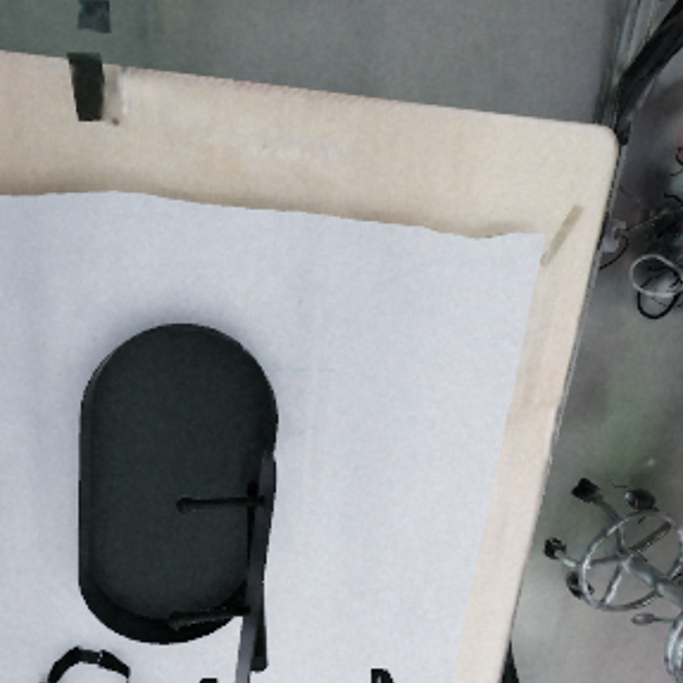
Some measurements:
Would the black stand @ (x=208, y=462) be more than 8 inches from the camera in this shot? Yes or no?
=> yes
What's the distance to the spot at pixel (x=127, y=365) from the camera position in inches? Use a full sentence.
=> The photo places the spot at pixel (x=127, y=365) at a depth of 13.6 inches.
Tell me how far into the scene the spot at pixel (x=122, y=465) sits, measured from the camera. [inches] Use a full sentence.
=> The distance between the lens and the spot at pixel (x=122, y=465) is 14.0 inches.
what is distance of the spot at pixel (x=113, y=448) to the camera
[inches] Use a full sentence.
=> The spot at pixel (x=113, y=448) has a depth from the camera of 13.9 inches.
